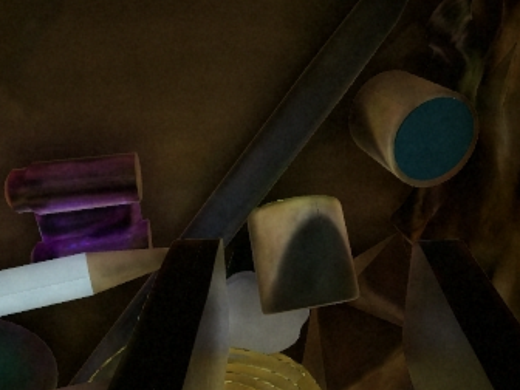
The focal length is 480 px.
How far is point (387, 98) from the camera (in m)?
0.087
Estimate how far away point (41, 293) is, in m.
0.076
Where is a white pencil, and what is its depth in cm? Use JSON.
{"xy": [115, 270], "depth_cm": 7.9}
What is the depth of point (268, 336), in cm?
10.4
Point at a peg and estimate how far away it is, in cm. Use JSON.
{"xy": [314, 268], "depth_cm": 8.1}
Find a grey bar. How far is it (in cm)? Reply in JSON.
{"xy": [390, 2], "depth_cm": 8.2}
